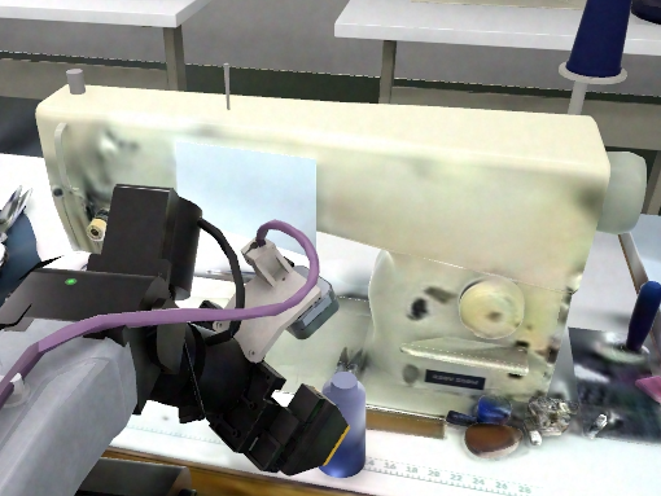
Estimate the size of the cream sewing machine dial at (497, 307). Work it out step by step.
Real span: about 5.7 cm
Edges: (458, 307), (523, 307)
Span in the image = 523 - 458 = 65 px
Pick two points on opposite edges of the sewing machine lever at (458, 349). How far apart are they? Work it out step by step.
Real span: about 10.6 cm
Edges: (414, 341), (527, 362)
Span in the image = sqrt((527 - 414)^2 + (362 - 341)^2) = 115 px
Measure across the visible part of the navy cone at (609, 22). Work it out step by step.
Real span: about 5.1 cm
Edges: (581, 18), (628, 25)
Span in the image = sqrt((628 - 581)^2 + (25 - 18)^2) = 48 px
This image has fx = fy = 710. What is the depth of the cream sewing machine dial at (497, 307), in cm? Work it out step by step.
Depth = focal length * real span / span in the image = 710 * 5.7 / 65 = 62.3 cm
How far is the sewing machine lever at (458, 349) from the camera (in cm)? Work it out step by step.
Depth = focal length * real span / span in the image = 710 * 10.6 / 115 = 65.4 cm
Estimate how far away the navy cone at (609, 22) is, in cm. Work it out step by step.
Depth = focal length * real span / span in the image = 710 * 5.1 / 48 = 75.4 cm
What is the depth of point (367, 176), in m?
0.649
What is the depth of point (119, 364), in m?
0.327
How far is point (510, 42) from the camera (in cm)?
186.3
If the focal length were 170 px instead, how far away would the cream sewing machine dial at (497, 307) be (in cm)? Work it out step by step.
Depth = focal length * real span / span in the image = 170 * 5.7 / 65 = 14.9 cm
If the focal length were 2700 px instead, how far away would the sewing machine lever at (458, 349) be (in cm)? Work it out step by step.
Depth = focal length * real span / span in the image = 2700 * 10.6 / 115 = 248.9 cm
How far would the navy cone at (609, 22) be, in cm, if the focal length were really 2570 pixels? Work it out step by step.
Depth = focal length * real span / span in the image = 2570 * 5.1 / 48 = 273.1 cm
